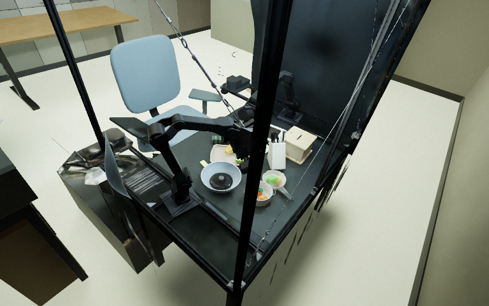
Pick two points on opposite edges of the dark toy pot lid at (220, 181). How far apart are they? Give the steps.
Real span ≈ 11.2 cm
Opposite edges: (209, 181), (232, 181)
Span in pixels = 232 − 209 = 23 px
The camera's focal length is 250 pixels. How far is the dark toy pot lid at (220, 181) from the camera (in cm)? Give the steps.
Distance from the camera = focal length × real span / span in pixels = 250 × 11.2 / 23 = 121.7 cm
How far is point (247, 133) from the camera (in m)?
0.40
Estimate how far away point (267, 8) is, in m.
1.60
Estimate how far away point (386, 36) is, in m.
1.24
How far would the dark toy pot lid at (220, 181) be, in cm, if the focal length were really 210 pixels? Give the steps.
Distance from the camera = focal length × real span / span in pixels = 210 × 11.2 / 23 = 102.3 cm
